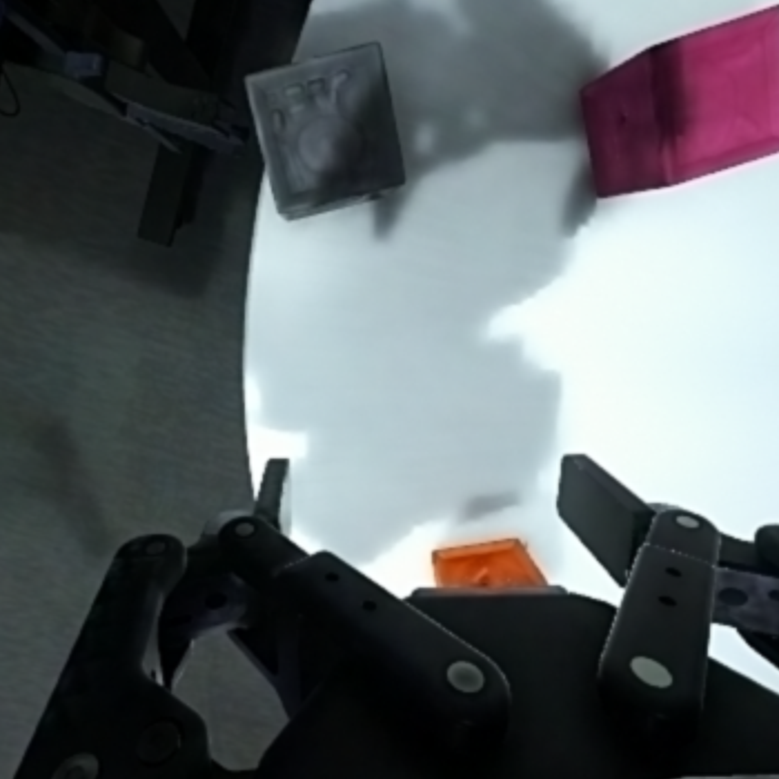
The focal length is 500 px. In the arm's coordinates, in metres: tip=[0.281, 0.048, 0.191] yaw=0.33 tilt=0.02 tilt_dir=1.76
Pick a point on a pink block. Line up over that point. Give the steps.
Pink block: at (711, 101)
Where the gripper would land: (378, 381)
Offset right in the picture ≈ 0.123 m
Offset up in the picture ≈ 0.129 m
Picture right, in the arm's axes = (cos(yaw), sin(yaw)) = (cos(0.33), sin(0.33)) = (0.946, 0.324)
Picture up, in the arm's axes = (-sin(yaw), cos(yaw)) = (-0.324, 0.946)
Move = offset right × picture right + offset up × picture up = 0.123 × (0.946, 0.324) + 0.129 × (-0.324, 0.946) = (0.075, 0.162) m
Target = tip + move = (0.281, 0.048) + (0.075, 0.162) = (0.356, 0.210) m
Length of the move = √(0.075² + 0.162²) = 0.179 m
Lined up already (within 0.02 m)? 0.179 ≥ 0.02, so no
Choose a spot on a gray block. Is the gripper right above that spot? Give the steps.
Gray block: at (337, 161)
Where the gripper would land: (378, 381)
Offset right in the picture ≈ -0.026 m
Offset up in the picture ≈ 0.107 m
Picture right, in the arm's axes = (cos(yaw), sin(yaw)) = (cos(0.33), sin(0.33)) = (0.946, 0.324)
Picture up, in the arm's axes = (-sin(yaw), cos(yaw)) = (-0.324, 0.946)
Move = offset right × picture right + offset up × picture up = -0.026 × (0.946, 0.324) + 0.107 × (-0.324, 0.946) = (-0.059, 0.093) m
Target = tip + move = (0.281, 0.048) + (-0.059, 0.093) = (0.222, 0.141) m
Length of the move = √((-0.059)² + 0.093²) = 0.110 m
Lined up (within 0.02 m)? 0.110 ≥ 0.02, so no
